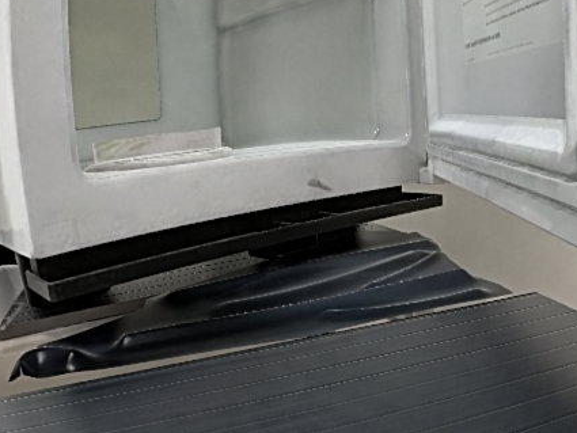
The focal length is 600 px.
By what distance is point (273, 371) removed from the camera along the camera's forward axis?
0.243 meters

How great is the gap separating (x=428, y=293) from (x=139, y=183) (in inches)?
6.74

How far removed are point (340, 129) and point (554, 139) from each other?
31.4 centimetres

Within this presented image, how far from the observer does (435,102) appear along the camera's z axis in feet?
1.416

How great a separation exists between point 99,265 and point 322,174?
0.162m

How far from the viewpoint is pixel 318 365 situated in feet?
0.797

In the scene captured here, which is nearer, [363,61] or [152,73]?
[363,61]

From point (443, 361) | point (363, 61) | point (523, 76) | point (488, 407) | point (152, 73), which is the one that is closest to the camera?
point (488, 407)

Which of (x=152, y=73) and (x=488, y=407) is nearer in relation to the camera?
(x=488, y=407)

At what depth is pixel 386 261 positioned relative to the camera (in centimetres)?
37.6

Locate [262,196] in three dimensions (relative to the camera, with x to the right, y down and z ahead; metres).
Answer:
(-0.017, -0.013, 0.385)

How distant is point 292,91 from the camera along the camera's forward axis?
571 millimetres

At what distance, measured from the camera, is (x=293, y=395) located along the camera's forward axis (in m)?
0.219

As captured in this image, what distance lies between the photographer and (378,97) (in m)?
0.488

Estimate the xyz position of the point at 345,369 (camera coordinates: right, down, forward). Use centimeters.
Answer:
(2.3, 6.2, 23.6)

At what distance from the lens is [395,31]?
0.464 m

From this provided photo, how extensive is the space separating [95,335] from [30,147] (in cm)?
10.5
